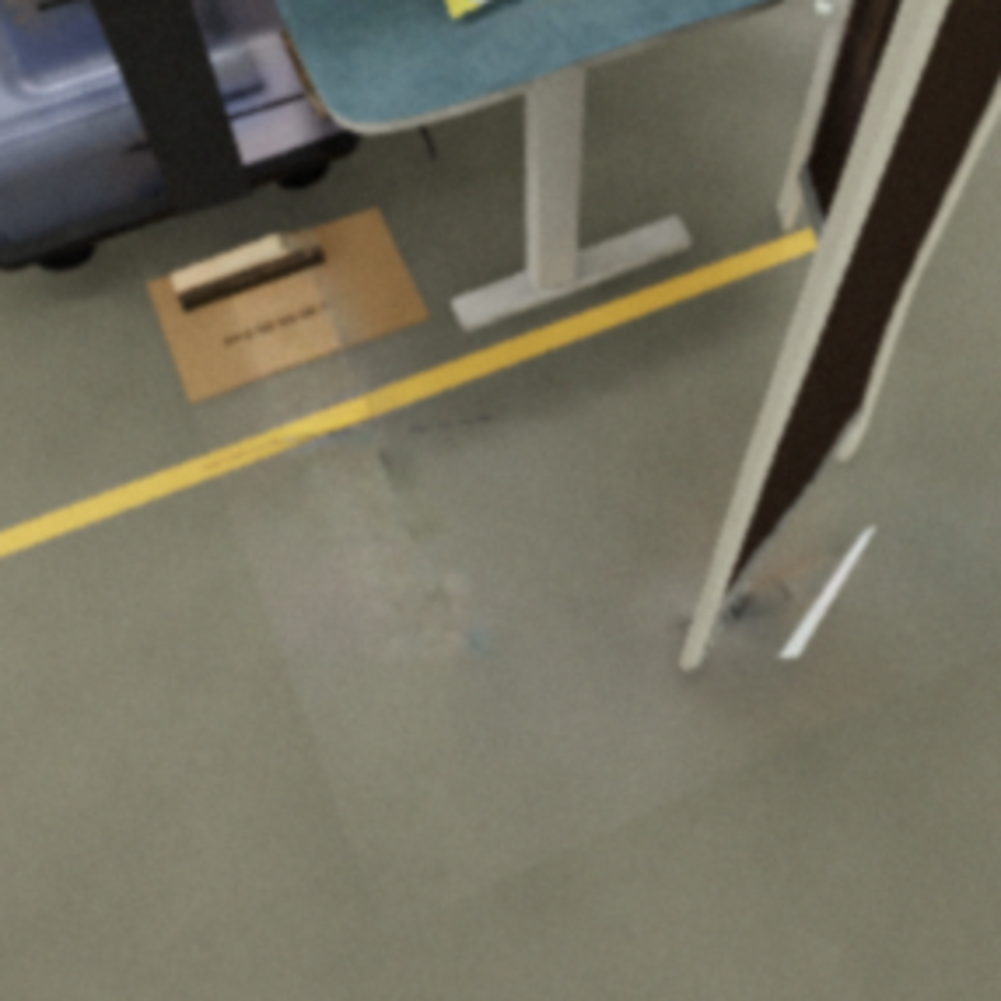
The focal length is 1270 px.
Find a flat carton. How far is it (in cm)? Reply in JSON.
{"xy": [372, 271], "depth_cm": 247.2}
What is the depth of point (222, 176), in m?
2.289
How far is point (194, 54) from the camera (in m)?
2.026
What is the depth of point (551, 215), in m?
2.215
